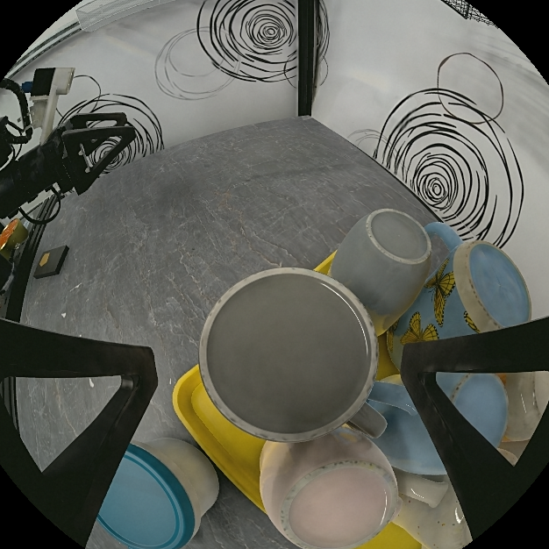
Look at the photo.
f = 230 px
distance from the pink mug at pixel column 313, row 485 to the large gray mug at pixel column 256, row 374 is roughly 5.7 cm
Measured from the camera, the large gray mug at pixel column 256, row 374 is 8.4 cm away.
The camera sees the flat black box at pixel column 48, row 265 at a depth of 25.3 cm.
